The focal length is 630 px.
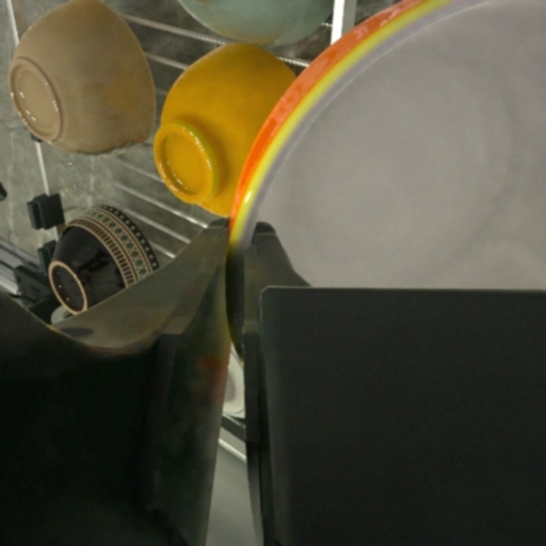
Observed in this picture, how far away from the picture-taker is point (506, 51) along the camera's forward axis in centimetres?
15.2

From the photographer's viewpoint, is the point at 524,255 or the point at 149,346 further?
the point at 524,255

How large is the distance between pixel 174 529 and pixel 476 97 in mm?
134

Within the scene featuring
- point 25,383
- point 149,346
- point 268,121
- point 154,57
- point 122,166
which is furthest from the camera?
point 122,166

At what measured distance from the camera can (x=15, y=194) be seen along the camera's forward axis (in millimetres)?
766

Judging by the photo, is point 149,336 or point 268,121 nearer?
point 149,336

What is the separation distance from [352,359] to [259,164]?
0.281 feet

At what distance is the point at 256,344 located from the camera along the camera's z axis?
0.076m

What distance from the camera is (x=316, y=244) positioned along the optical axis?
17.9cm

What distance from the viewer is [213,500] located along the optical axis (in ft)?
2.599

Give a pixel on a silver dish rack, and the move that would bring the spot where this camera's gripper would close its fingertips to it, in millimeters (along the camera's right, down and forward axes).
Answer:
(46, 214), offset (-199, -40, 436)

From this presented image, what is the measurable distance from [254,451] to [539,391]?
0.131 ft

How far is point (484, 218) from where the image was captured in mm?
189

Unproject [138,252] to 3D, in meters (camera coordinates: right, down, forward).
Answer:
(-0.114, -0.018, 0.536)

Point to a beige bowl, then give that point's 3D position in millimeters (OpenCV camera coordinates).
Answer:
(86, 53), at (-124, -146, 422)

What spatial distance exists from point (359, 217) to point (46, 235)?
65.3 centimetres

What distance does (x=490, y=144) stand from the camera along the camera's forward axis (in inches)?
6.99

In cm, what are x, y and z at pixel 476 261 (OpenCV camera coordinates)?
(6.1, -0.3, 19.1)

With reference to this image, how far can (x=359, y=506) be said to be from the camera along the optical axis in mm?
27
